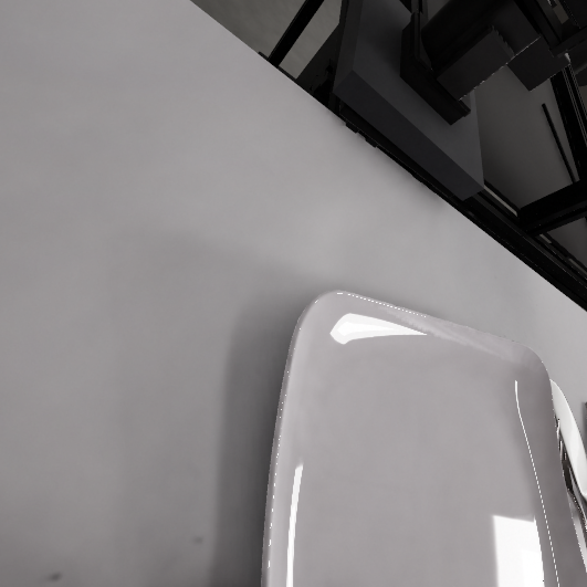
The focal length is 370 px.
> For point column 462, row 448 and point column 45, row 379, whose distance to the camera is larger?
point column 462, row 448
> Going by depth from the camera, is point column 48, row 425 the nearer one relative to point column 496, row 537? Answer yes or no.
yes
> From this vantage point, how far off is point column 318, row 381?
0.170 metres
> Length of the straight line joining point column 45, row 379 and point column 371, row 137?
0.246 metres
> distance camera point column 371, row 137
0.268 metres
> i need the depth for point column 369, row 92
0.238 metres
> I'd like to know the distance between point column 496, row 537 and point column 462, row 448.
0.051 metres
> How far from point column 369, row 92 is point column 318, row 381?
0.186 metres
